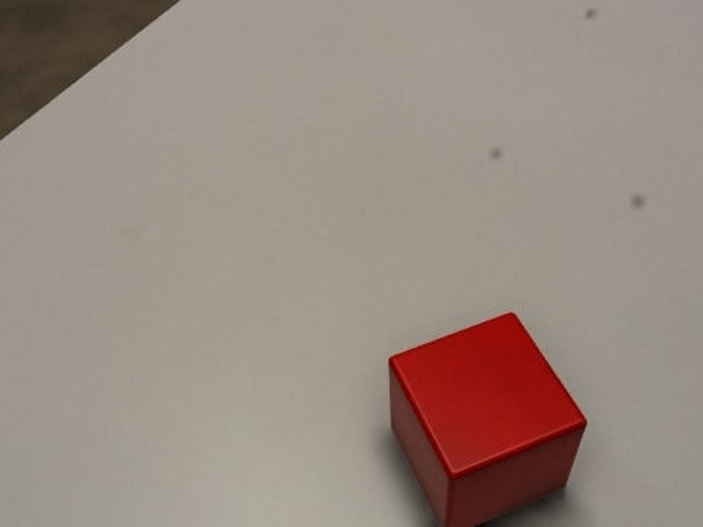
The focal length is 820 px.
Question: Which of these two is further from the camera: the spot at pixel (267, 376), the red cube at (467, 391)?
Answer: the spot at pixel (267, 376)

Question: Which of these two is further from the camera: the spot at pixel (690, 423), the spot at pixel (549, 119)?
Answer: the spot at pixel (549, 119)

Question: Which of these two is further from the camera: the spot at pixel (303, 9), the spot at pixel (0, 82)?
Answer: the spot at pixel (0, 82)

